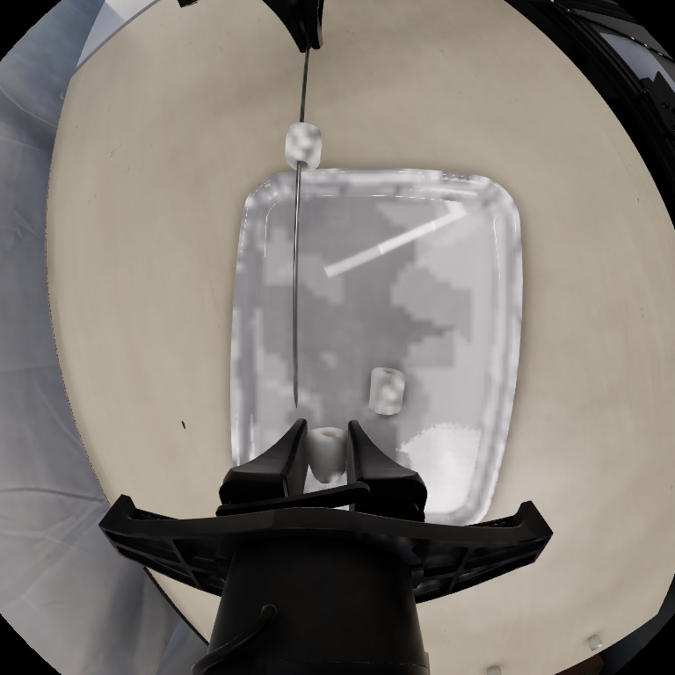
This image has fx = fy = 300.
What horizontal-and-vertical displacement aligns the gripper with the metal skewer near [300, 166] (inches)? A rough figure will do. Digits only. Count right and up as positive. [-1, 6]
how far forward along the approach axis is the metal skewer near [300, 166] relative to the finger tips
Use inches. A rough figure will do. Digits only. 1
